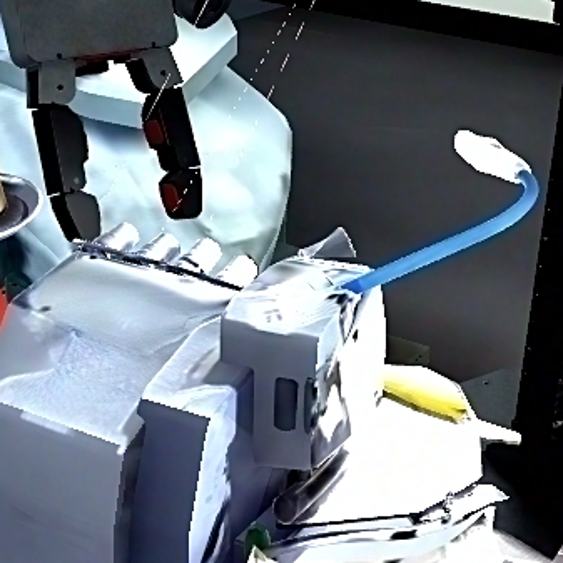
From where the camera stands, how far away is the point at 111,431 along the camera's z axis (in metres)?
0.696

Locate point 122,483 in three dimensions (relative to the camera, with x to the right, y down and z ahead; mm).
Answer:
(-93, 118, 689)

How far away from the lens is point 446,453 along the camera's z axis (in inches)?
31.37

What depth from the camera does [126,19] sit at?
4.100 ft

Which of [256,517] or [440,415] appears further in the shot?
[440,415]

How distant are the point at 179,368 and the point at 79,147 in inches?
22.39

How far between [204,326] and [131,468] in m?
0.100

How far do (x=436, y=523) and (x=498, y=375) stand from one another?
1.135 metres

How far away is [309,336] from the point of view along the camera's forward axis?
0.675 meters

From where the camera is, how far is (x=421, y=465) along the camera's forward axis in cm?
78.3

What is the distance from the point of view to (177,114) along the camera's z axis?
1.286 meters

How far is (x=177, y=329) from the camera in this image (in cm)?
75.7

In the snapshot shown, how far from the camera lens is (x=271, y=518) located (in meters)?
0.748

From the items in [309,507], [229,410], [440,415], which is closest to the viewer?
[229,410]

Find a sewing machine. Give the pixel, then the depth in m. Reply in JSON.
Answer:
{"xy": [144, 426], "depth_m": 0.694}

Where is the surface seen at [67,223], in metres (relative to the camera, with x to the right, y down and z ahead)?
(-0.221, -0.060, 1.233)

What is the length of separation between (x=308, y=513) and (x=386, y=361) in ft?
4.567

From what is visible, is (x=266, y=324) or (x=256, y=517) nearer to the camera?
(x=266, y=324)
